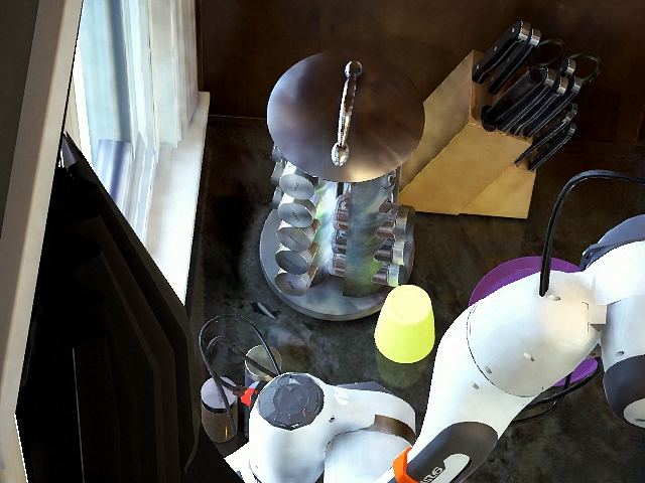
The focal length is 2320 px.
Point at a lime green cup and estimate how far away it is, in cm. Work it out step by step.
Location: (403, 320)
Edges: (376, 324), (434, 324)
Span in the image = 434 - 376 = 58 px
True span ~ 7.1 cm
Distance = focal length * true span / span in the image = 2320 * 7.1 / 58 = 284.0 cm
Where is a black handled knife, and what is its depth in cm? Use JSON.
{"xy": [518, 111], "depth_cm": 277.6}
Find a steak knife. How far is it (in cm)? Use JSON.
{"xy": [545, 136], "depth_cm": 282.5}
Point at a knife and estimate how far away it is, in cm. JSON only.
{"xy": [510, 68], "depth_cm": 278.7}
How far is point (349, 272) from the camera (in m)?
2.84
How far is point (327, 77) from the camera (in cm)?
267.6
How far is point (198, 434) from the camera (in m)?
2.21
